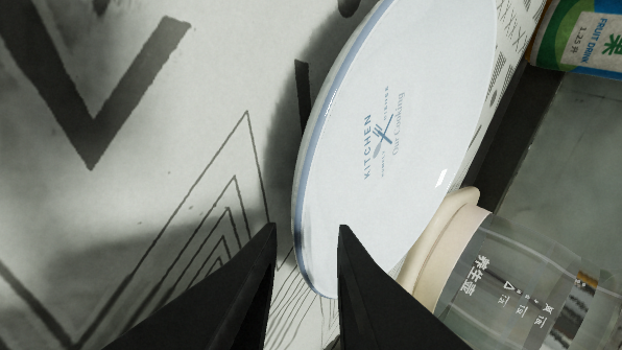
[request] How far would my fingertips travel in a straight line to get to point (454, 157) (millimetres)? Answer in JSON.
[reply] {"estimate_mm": 149}
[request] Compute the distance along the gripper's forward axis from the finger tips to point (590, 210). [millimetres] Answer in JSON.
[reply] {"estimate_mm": 209}
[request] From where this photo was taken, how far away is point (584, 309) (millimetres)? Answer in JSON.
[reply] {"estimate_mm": 257}
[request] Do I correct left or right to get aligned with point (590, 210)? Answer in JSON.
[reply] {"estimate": "right"}
